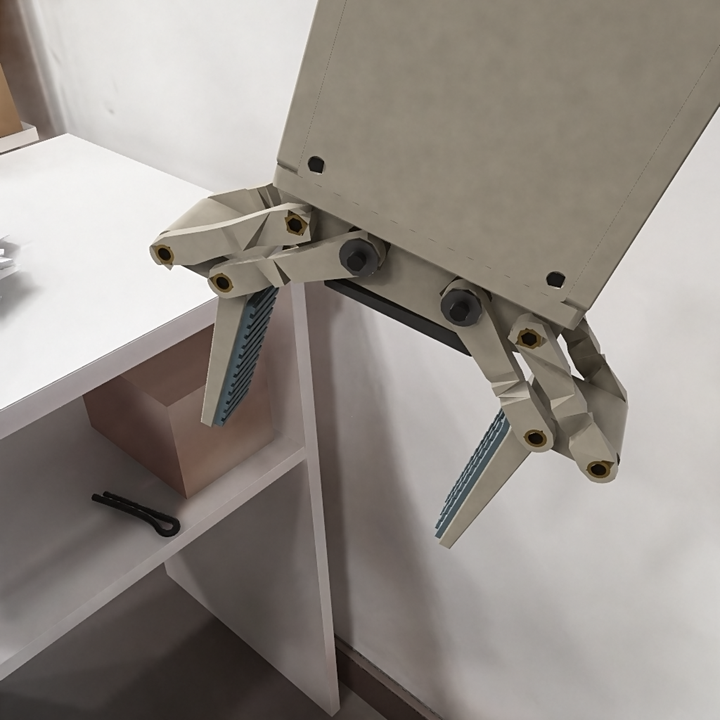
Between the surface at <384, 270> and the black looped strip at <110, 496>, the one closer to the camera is the surface at <384, 270>.
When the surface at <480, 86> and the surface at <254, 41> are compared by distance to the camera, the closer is the surface at <480, 86>.
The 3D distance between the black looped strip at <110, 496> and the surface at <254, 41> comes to 418mm.
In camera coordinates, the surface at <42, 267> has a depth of 671mm.
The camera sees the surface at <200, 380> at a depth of 723mm.
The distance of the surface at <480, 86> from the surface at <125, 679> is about 1152mm.
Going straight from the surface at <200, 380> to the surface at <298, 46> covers 288mm.
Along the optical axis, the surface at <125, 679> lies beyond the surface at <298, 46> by 512mm.
